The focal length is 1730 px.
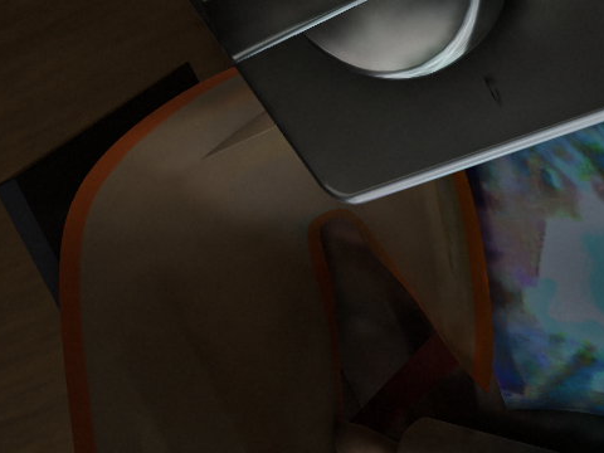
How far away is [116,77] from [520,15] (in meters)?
1.041

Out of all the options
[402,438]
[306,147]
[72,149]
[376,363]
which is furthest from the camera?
[376,363]

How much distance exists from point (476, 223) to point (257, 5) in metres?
0.665

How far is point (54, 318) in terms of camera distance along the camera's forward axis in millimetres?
1422

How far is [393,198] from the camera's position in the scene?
1081 mm

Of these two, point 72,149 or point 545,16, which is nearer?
point 545,16

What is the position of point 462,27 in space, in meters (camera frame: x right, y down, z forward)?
(0.029, -0.036, 0.312)

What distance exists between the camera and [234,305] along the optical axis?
109.5 centimetres

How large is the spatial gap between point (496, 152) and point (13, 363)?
1147mm

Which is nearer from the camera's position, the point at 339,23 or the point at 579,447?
the point at 339,23

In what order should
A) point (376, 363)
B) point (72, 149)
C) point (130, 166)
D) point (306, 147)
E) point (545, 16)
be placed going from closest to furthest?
1. point (545, 16)
2. point (306, 147)
3. point (130, 166)
4. point (72, 149)
5. point (376, 363)

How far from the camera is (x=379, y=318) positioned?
1.232 metres

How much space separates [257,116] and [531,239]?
17.0 centimetres

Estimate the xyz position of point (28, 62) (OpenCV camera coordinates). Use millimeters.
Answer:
(-215, -129, 1359)

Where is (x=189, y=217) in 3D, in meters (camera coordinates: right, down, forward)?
(-0.068, -0.006, 1.045)

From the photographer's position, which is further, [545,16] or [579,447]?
[579,447]

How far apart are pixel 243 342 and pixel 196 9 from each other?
28.99 inches

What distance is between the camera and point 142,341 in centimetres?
99.7

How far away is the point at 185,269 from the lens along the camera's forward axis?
105.1 centimetres

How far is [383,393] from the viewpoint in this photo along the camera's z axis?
46.14 inches

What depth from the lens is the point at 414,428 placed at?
1110mm

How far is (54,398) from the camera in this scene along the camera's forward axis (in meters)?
1.444

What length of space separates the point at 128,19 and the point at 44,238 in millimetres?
396
